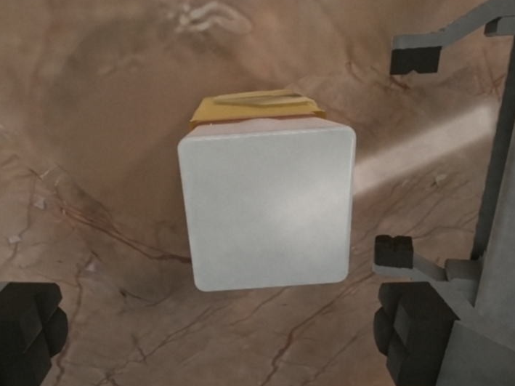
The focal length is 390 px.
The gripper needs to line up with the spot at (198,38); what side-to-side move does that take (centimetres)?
Left 2.0 centimetres
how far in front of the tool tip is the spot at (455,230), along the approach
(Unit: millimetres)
186 millimetres
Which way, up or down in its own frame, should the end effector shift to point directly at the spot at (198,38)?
Up
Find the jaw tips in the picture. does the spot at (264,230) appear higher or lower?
Higher
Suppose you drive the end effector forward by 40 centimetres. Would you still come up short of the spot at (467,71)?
No
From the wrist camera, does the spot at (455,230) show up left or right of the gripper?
Right
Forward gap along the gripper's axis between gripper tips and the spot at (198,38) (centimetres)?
18.2 centimetres
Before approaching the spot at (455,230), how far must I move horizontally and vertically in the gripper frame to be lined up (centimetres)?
Right 16.5 centimetres and down 6.3 centimetres
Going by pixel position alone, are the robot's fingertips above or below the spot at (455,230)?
Below
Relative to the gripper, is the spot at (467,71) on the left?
No
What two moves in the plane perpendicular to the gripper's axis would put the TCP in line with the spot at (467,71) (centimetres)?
Right 14.8 centimetres and up 4.6 centimetres
